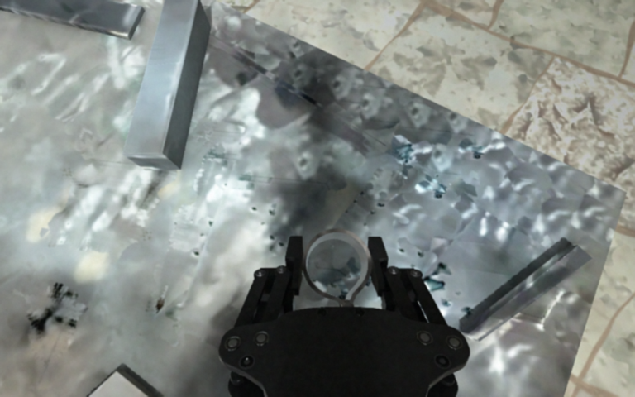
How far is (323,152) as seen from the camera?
320 millimetres

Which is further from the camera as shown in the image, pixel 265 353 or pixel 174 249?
pixel 174 249

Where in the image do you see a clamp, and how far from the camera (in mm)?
(347, 238), 186 mm

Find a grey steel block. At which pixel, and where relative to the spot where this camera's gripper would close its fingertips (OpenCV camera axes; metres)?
(189, 39), offset (-0.133, -0.182, 0.125)

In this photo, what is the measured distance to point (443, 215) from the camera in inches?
11.92

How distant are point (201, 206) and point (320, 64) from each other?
0.639 feet

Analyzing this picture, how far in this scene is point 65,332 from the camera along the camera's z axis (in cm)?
27.3

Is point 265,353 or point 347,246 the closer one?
point 265,353

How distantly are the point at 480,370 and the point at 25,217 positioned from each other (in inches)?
16.85

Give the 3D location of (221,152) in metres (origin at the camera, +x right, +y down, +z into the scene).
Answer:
(-0.095, -0.045, 0.319)

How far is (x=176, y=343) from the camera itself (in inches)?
10.68

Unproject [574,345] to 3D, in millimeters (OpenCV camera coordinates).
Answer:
(217, 124, 273)

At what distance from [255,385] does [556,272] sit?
27.0 centimetres

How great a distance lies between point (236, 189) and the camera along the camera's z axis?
309mm

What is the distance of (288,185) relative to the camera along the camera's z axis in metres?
0.31

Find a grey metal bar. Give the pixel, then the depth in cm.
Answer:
(560,264), 27.5 cm

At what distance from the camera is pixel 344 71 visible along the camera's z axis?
346 mm

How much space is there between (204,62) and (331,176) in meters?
0.19

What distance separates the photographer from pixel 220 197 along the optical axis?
0.31 m

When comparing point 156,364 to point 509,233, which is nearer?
point 156,364
